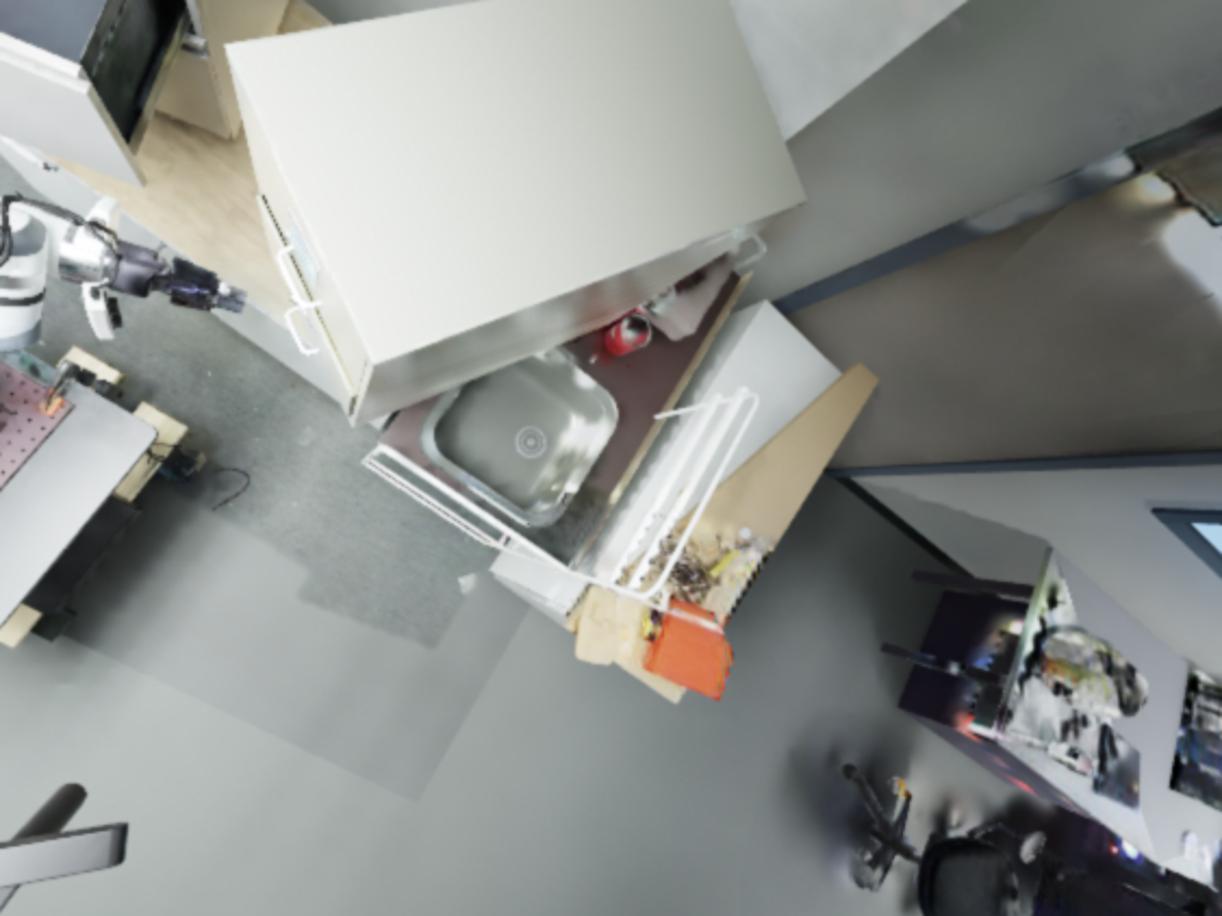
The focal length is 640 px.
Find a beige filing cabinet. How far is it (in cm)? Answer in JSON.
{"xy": [545, 187], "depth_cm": 83.1}
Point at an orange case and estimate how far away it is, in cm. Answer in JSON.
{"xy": [702, 647], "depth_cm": 170.2}
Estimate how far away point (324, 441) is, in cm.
224.6
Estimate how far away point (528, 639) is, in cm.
245.7
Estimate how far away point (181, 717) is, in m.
2.03
